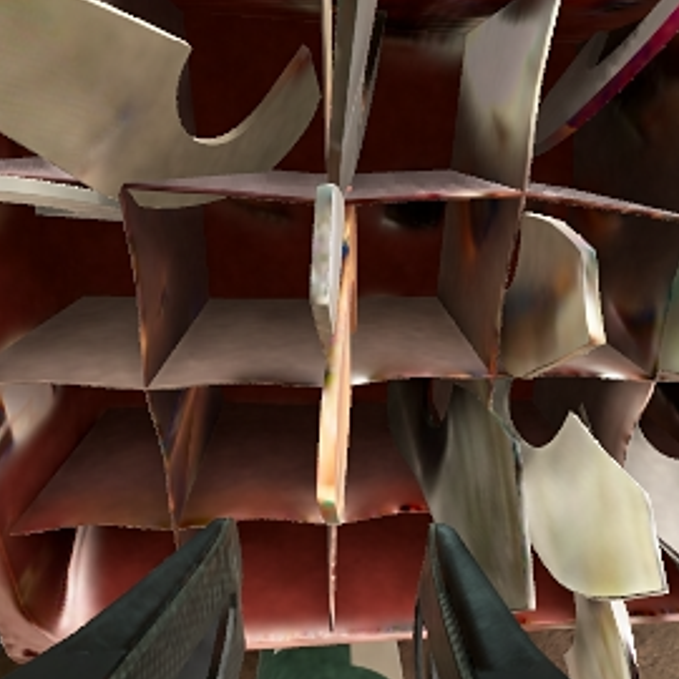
Query: How much farther from the camera is pixel (303, 313) than pixel (474, 365)? Answer in centimetres. Round it.
Result: about 6 cm
Query: am i right that pixel (194, 350) is further from camera than pixel (536, 3)
Result: yes
Query: How far does pixel (587, 506) lie from the point of view of this shot? Answer in centimetres. Round it.
Result: about 18 cm
